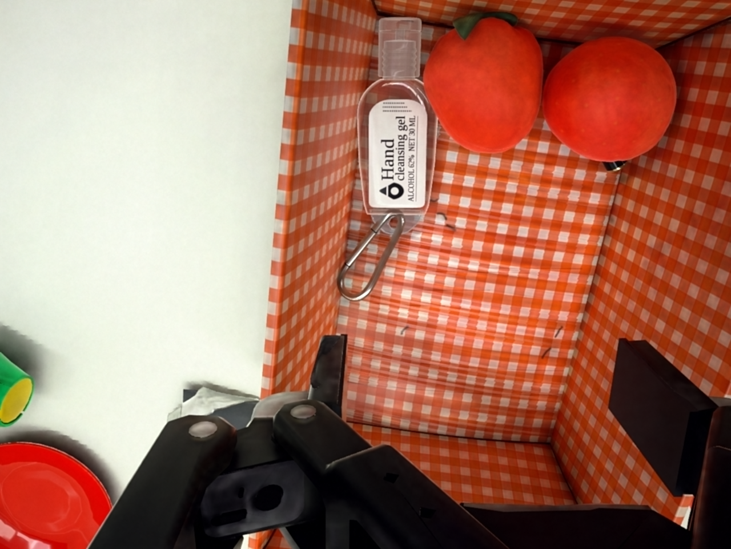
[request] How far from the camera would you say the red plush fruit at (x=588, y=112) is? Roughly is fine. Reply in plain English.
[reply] It's roughly 23 cm from the lens.
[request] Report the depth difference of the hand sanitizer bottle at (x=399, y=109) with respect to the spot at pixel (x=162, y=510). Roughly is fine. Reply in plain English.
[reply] 18 cm behind.
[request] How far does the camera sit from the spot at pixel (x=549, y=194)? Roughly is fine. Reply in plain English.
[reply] It's roughly 30 cm from the lens.
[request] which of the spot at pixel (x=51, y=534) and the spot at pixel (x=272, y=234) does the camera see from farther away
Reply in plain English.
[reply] That's the spot at pixel (x=51, y=534).
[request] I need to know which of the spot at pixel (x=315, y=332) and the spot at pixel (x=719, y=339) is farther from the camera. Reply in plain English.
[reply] The spot at pixel (x=315, y=332) is the more distant one.
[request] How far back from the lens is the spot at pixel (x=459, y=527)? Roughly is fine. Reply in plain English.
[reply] I'd estimate 8 cm.
